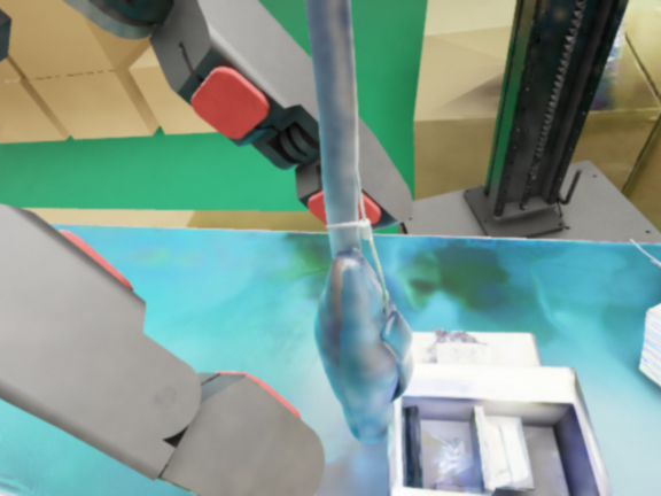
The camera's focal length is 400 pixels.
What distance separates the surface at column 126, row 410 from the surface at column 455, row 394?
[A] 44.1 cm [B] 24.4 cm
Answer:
[B]
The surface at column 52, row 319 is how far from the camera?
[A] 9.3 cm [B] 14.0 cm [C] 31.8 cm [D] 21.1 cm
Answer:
[A]
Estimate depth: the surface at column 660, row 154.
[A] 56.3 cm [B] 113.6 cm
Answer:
[B]
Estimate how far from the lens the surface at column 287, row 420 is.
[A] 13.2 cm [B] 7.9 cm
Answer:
[A]
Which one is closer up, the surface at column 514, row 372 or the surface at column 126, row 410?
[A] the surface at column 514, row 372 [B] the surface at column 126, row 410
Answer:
[B]
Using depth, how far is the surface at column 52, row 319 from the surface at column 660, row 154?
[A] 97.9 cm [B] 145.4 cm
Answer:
[B]
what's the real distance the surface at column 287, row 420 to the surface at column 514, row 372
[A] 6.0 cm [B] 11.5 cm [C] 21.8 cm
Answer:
[C]
